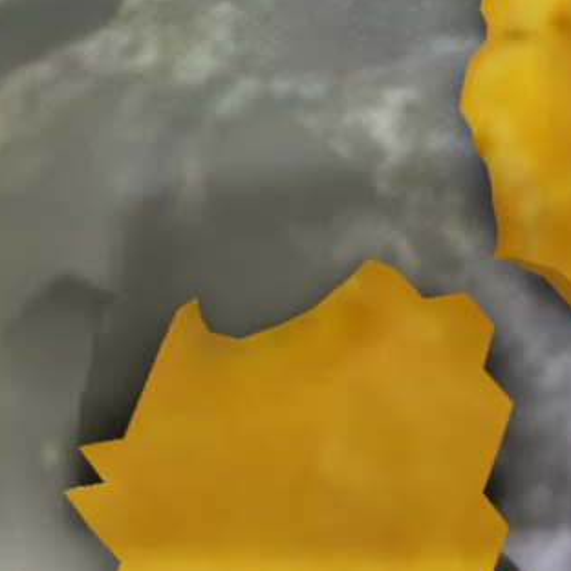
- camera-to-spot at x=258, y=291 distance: 10.6 centimeters
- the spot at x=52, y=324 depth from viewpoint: 10.5 centimeters
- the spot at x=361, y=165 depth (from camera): 11.0 centimeters
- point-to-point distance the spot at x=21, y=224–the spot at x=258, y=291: 4.0 centimeters
